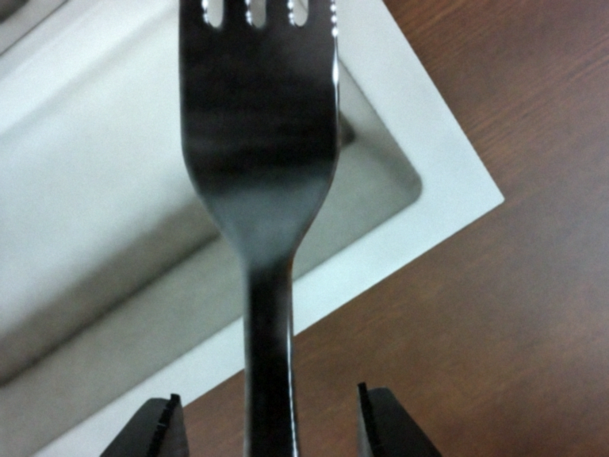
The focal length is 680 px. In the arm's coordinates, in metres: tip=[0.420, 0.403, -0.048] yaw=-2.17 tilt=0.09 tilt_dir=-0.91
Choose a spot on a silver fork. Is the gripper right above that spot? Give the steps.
Silver fork: at (255, 83)
Where the gripper would land: (269, 406)
Error right in the picture ≈ 0.001 m
Error up in the picture ≈ 0.043 m
Picture right, in the arm's axes = (cos(yaw), sin(yaw)) = (cos(-2.17), sin(-2.17)) = (-0.564, -0.826)
Picture up, in the arm's axes = (-sin(yaw), cos(yaw)) = (0.826, -0.564)
Move = error right * picture right + error up * picture up = 0.001 * (-0.564, -0.826) + 0.043 * (0.826, -0.564) = (0.035, -0.025) m
Target = tip + move = (0.420, 0.403) + (0.035, -0.025) = (0.455, 0.378) m
Length of the move = sqrt(0.035^2 + (-0.025)^2) = 0.043 m
Lined up (within 0.02 m)? 0.043 >= 0.02, so no
